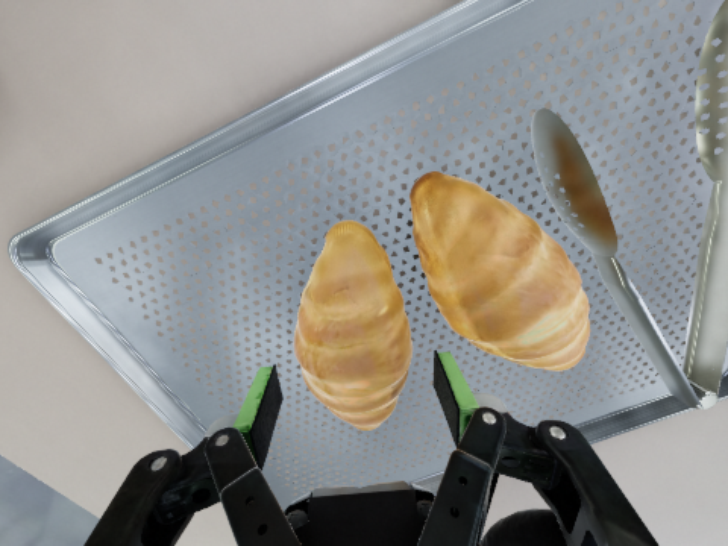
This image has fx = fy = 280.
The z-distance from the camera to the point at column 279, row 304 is 18.8 centimeters.
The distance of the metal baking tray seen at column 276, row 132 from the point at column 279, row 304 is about 10.2 centimeters.
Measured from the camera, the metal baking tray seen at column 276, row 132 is 15.0 centimeters away.
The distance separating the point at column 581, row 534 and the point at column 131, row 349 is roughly 24.7 centimeters.
